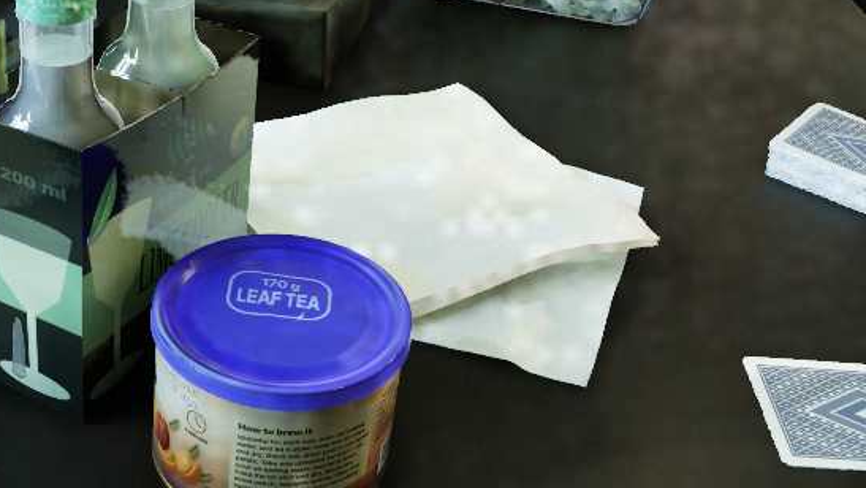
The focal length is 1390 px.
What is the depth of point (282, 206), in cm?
60.8
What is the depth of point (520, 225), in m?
0.599
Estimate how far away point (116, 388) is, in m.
0.513
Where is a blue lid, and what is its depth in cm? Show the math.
Position in the image: (331, 305)
Endpoints: (150, 312), (411, 332)
Size in the image = √((411 - 150)² + (332 - 312)²) = 262 px
True size ≈ 8.6 cm
Depth = focal length · true size / size in the image = 1390 · 8.6 / 262 = 45.6 cm
